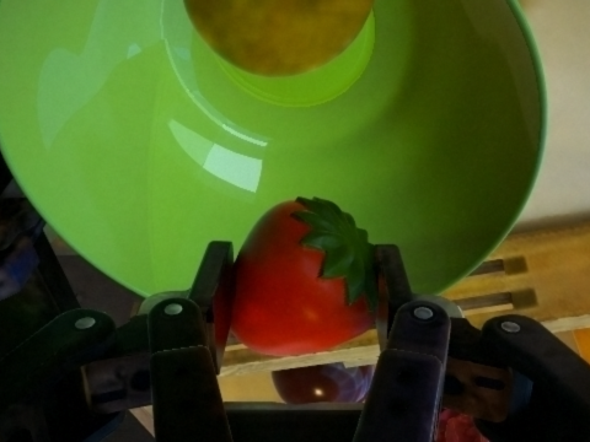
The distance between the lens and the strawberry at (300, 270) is 15.6 cm.
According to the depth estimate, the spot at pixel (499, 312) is 25.9 cm from the camera.
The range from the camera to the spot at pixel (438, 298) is 15.3 cm.
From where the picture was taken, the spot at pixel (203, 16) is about 18.1 cm away.
